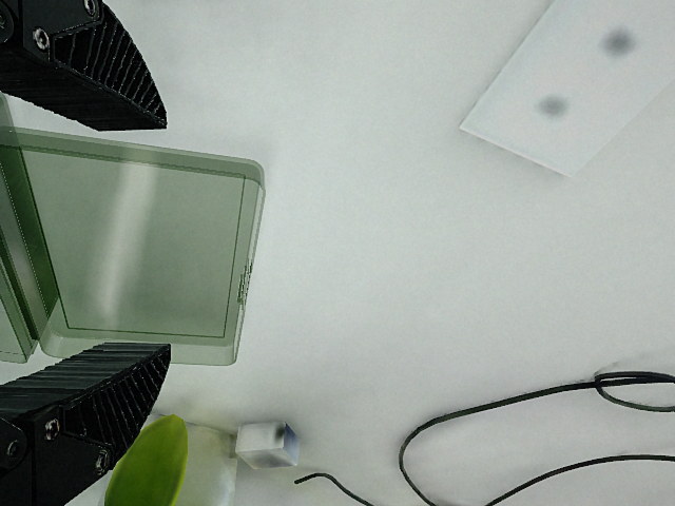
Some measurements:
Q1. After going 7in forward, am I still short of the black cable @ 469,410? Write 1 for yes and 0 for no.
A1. 1

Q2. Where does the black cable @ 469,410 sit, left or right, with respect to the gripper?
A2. right

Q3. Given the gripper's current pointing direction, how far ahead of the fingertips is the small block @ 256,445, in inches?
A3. 10.2

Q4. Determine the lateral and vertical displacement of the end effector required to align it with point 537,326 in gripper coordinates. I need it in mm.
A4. right: 189, then down: 61

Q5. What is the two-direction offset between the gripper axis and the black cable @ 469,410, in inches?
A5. right: 6.1, then down: 5.9

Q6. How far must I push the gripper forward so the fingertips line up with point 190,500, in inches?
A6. 9.0

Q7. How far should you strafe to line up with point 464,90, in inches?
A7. right: 4.8

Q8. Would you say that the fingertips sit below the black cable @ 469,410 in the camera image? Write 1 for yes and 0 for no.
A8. 0

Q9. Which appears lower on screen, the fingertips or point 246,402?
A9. point 246,402

